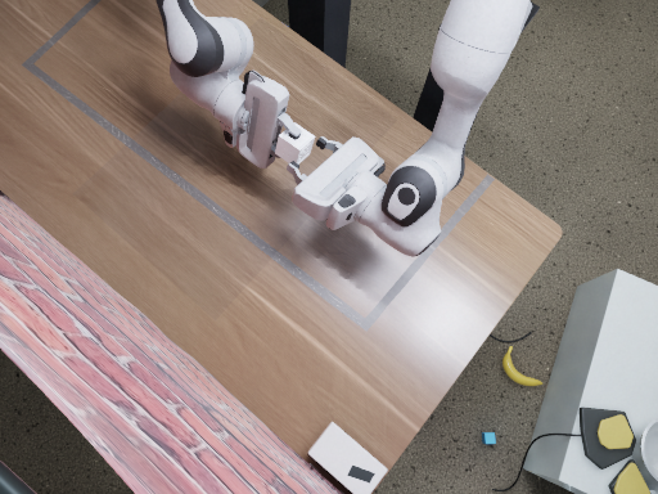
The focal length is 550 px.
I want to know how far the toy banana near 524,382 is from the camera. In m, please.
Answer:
2.01 meters.
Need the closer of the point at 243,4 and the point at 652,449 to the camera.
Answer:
The point at 243,4.
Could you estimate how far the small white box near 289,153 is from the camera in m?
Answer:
1.04 meters.
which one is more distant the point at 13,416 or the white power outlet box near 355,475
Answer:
The point at 13,416.
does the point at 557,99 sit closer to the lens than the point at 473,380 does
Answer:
No.
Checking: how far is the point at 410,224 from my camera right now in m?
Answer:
0.96 meters.
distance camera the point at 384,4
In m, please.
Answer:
2.48 meters.
